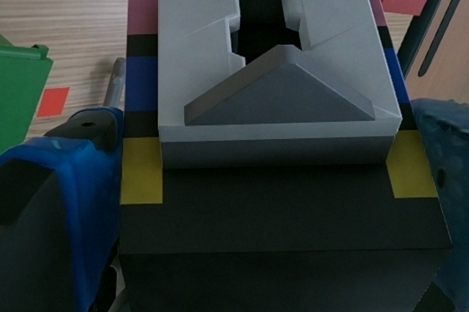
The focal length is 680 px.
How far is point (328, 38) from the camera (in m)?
0.099
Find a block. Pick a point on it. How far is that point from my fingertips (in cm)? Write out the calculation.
Where the fingertips would meet: pixel (253, 115), depth ≈ 12.2 cm
Block: pixel (213, 199), depth ≈ 9.6 cm
Ahead = object depth - fingertip depth = 9.6 - 12.2 = -2.6 cm
Right of the fingertips ≈ -1.0 cm
Down from the fingertips ≈ 0.9 cm
Total distance = sqrt(ahead^2 + right^2 + down^2) = sqrt((-2.6)^2 + (-1.0)^2 + 0.9^2) = 2.9 cm
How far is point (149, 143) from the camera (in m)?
0.102
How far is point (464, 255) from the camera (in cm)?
9.8
